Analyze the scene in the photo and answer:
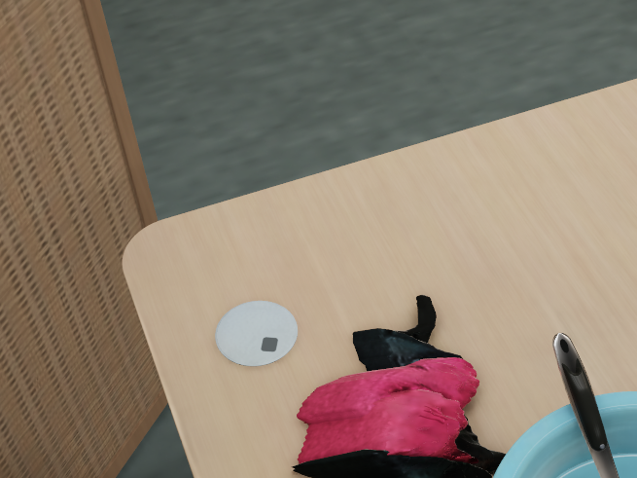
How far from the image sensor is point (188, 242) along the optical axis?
3.735 feet

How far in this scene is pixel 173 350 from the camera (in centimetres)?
104.5

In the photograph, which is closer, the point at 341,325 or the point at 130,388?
the point at 341,325

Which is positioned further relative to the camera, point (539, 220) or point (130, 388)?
point (130, 388)

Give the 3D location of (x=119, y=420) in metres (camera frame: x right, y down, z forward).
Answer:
(-0.307, 0.279, 1.711)

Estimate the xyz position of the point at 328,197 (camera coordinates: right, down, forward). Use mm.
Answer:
(10, -44, 1172)

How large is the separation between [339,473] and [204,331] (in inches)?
8.43

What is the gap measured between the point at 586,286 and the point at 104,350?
809 millimetres

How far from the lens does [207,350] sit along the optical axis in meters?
1.043

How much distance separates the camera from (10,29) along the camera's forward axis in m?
1.292

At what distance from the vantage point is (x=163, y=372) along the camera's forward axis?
3.376 ft

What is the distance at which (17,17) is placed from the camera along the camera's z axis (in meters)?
1.298

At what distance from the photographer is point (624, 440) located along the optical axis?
0.881 m

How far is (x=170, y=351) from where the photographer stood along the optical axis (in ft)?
3.427

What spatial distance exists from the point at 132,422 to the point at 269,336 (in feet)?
2.529

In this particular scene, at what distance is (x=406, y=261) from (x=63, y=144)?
0.543 meters
